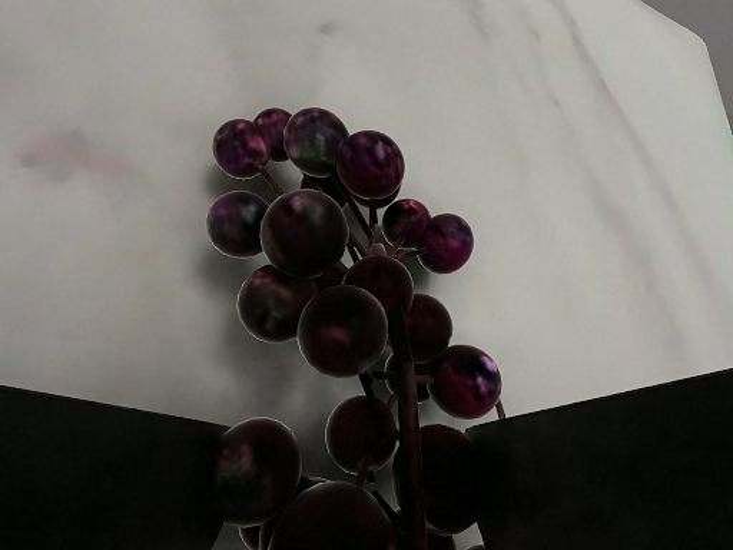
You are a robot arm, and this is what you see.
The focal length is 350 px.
What is the depth value of the dark red grapes at pixel (447,483)? Round it. Use a full sentence.
Answer: From where the picture was taken, the dark red grapes at pixel (447,483) is about 0.06 meters away.
Can you tell how far the surface at (345,317) is from the camera? Round it. Use a full sentence.
Answer: The distance between the lens and the surface at (345,317) is 0.06 meters.
In terms of distance from the camera, does the surface at (669,221) exceed the surface at (331,396)? Reply YES or NO.
Answer: YES
How far does the surface at (669,221) sit from the dark red grapes at pixel (447,483)? Round it. Use a full sentence.
Answer: The dark red grapes at pixel (447,483) and the surface at (669,221) are 0.21 meters apart.
Could you check if the surface at (143,2) is closer to the camera than 0.2 meters? Reply YES or NO.
Answer: YES
